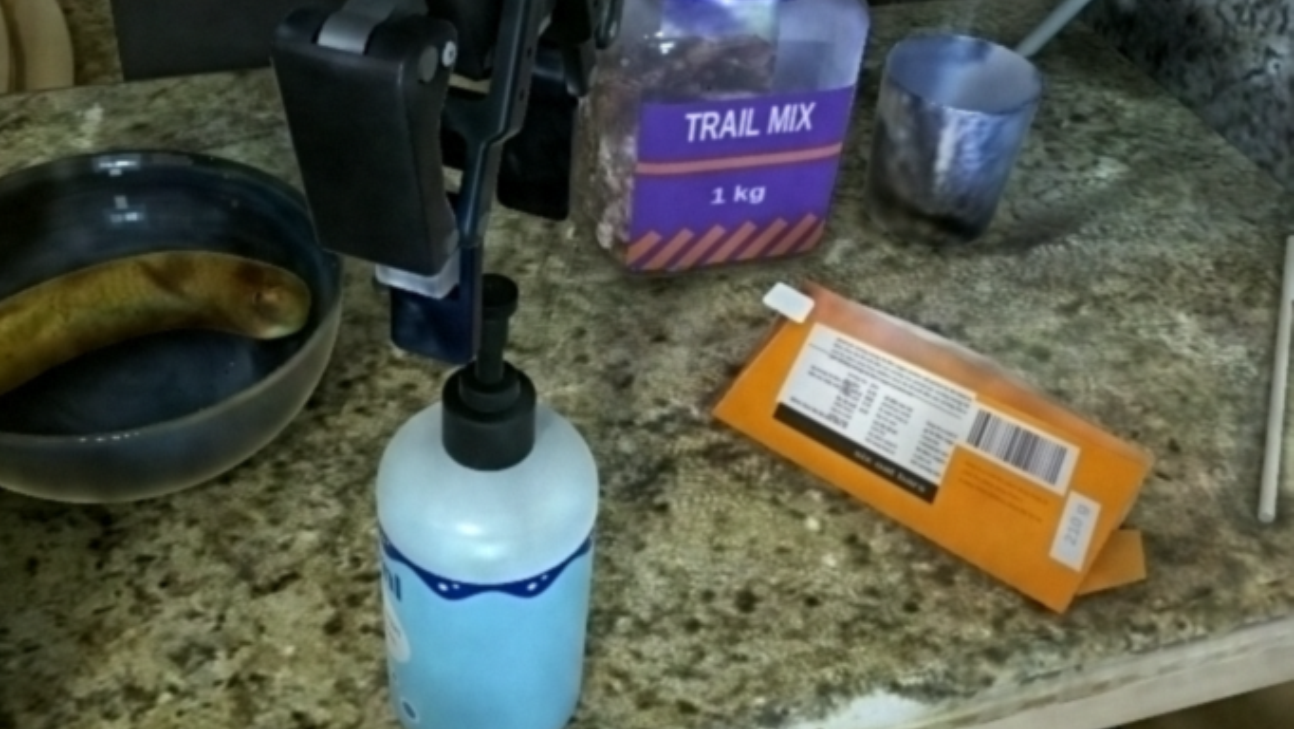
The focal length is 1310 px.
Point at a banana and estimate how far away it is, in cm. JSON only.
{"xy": [141, 289], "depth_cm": 55.9}
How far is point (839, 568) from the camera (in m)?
0.514
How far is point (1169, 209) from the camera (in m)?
0.714
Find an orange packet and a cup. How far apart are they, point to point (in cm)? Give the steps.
Orange packet: pixel (1036, 517), depth ≈ 51.2 cm
Cup: pixel (934, 118), depth ≈ 62.6 cm
Gap in the image plane ≈ 17.5 cm
Depth gap = 62.6 - 51.2 = 11.4 cm
Total distance = √(gap in the image plane² + depth gap²) = √(17.5² + 11.4²) = 20.9 cm
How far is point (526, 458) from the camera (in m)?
0.379
